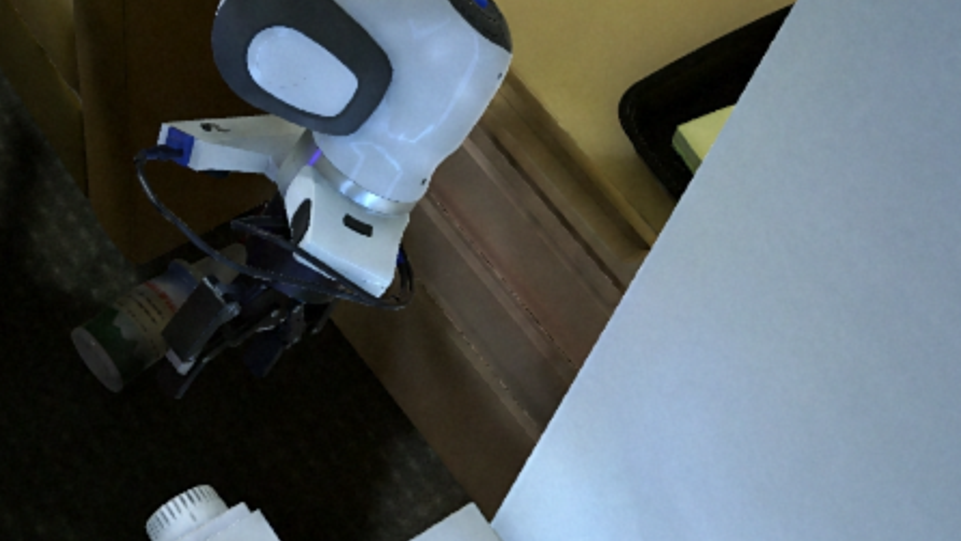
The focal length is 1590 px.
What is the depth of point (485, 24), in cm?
95.7
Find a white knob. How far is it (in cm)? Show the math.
Location: (195, 514)
Opposite edges: (148, 534), (217, 494)
Apparent size = sqrt((217 - 148)**2 + (534 - 494)**2) = 80 px
Actual size ~ 6.0 cm
Depth = focal length * actual size / apparent size = 1590 * 6.0 / 80 = 119.2 cm
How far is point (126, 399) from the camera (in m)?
1.874
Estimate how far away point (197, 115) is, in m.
1.624
